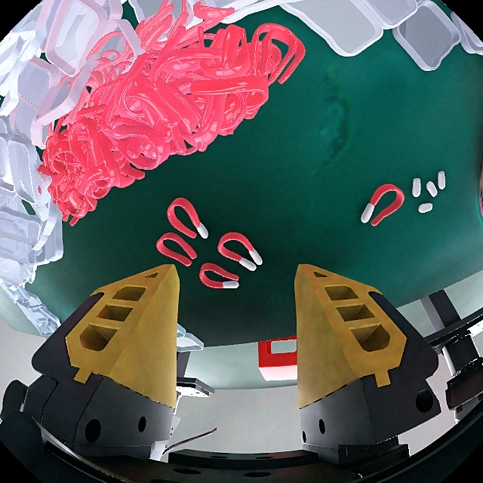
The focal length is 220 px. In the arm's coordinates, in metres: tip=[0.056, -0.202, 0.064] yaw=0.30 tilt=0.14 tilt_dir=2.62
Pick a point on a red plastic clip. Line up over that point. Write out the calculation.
Red plastic clip: at (220, 270)
Spot straight below the gripper: (248, 201)
Gap right in the picture ≈ -0.023 m
Gap up in the picture ≈ -0.063 m
Picture right, in the arm's axes = (cos(yaw), sin(yaw)) = (cos(0.30), sin(0.30)) = (0.955, 0.296)
Picture up, in the arm's axes = (-sin(yaw), cos(yaw)) = (-0.296, 0.955)
Move = gap right × picture right + gap up × picture up = -0.023 × (0.955, 0.296) + (-0.063) × (-0.296, 0.955) = (-0.003, -0.067) m
New position = tip + move = (0.056, -0.202) + (-0.003, -0.067) = (0.053, -0.269) m
Length of the move = √((-0.003)² + (-0.067)²) = 0.067 m
Lined up to begin with (within 0.02 m)? 0.067 ≥ 0.02, so no
